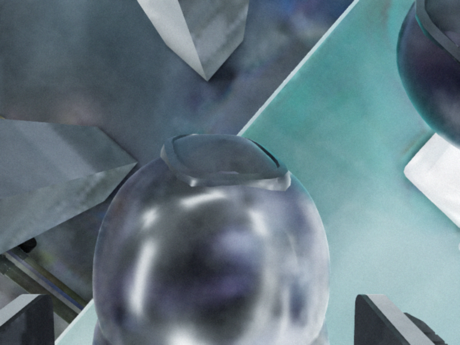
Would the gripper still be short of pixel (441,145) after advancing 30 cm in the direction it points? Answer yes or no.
No
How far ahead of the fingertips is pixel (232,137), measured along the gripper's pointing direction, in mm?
Approximately 22 mm
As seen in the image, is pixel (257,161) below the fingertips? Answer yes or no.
No
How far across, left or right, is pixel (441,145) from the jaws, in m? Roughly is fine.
Right by 0.13 m
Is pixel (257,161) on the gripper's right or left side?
Right
